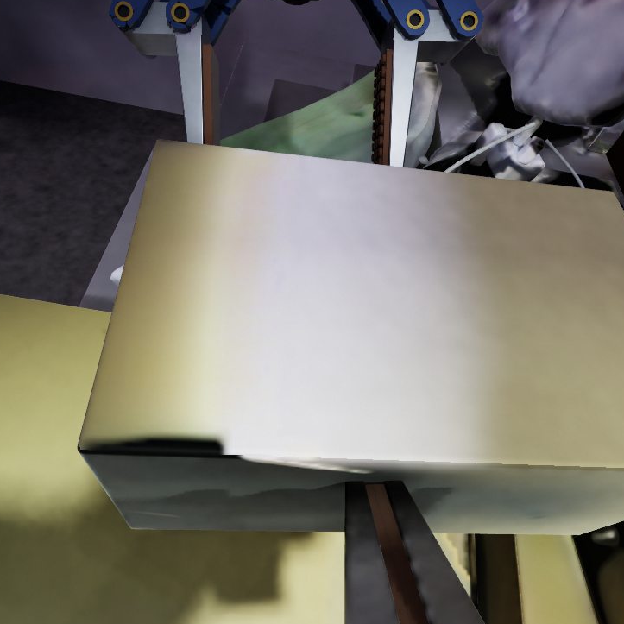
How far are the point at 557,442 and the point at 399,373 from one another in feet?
0.129

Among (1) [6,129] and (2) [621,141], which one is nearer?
(2) [621,141]

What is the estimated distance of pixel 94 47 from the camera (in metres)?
1.486

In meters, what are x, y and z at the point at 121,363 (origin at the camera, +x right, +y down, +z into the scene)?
(-0.042, 0.011, 0.107)

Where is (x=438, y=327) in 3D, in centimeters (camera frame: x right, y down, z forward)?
(3.3, 0.4, 12.7)

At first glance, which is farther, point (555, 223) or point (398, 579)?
point (555, 223)

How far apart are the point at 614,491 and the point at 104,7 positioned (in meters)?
1.707

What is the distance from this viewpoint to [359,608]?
7.6 cm

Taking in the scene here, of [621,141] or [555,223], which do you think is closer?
[555,223]

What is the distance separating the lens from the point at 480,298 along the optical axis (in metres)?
0.136

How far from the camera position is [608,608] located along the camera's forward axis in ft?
0.650

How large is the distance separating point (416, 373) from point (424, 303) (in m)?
0.022

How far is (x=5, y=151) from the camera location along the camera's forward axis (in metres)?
1.422

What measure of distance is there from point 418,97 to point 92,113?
4.640 feet

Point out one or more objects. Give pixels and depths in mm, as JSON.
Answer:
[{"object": "carton", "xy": [213, 396], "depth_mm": 107}]

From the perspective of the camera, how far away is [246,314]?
120 millimetres

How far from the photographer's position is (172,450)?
3.89 inches

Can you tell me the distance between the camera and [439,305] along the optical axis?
0.132m
